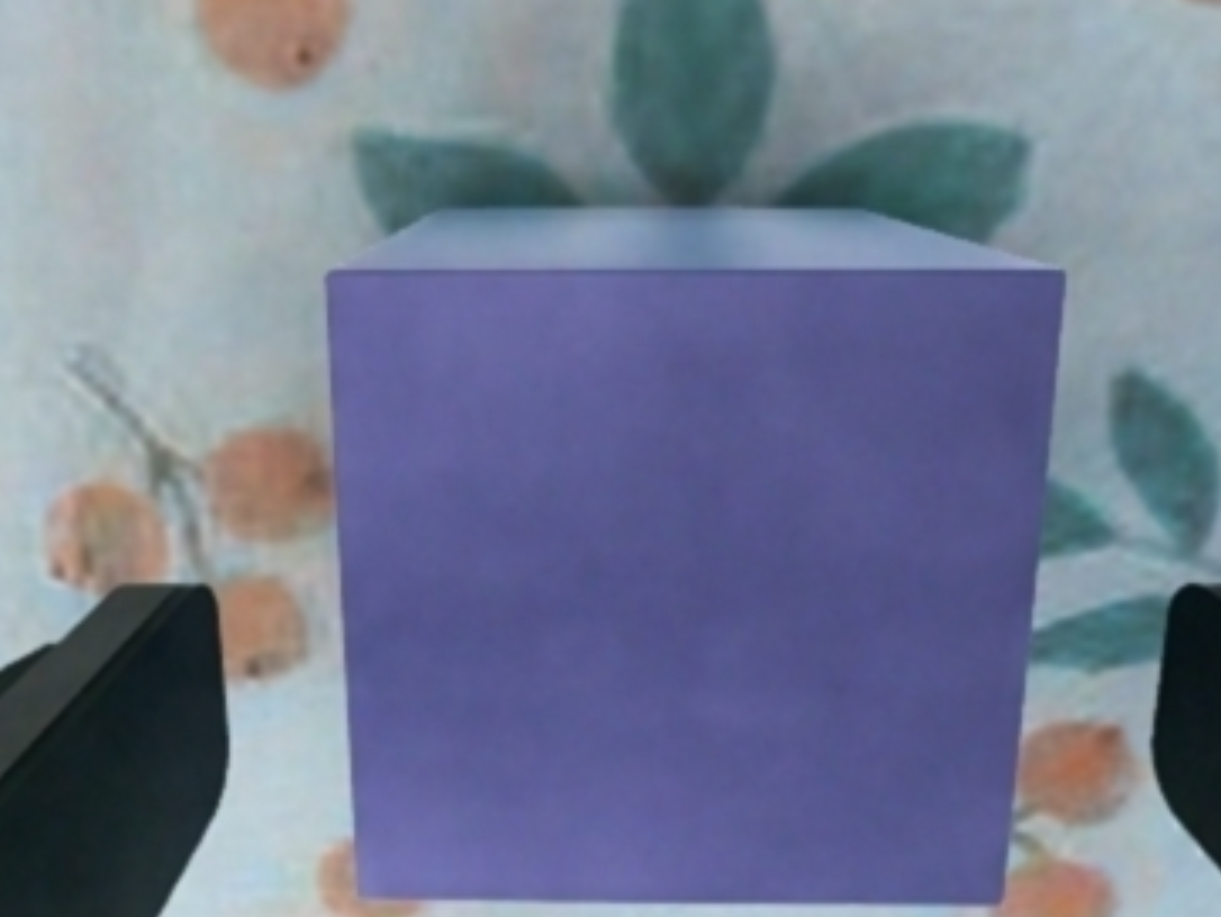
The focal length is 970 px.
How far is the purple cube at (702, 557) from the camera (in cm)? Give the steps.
True span ≈ 7.0 cm
Opposite edges: (341, 557), (1038, 557)
Span in pixels = 1038 - 341 = 697 px
Distance from the camera = focal length * true span / span in pixels = 970 * 7.0 / 697 = 9.7 cm
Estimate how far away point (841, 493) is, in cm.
9.5
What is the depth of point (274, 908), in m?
0.187
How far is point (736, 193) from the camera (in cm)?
15.9
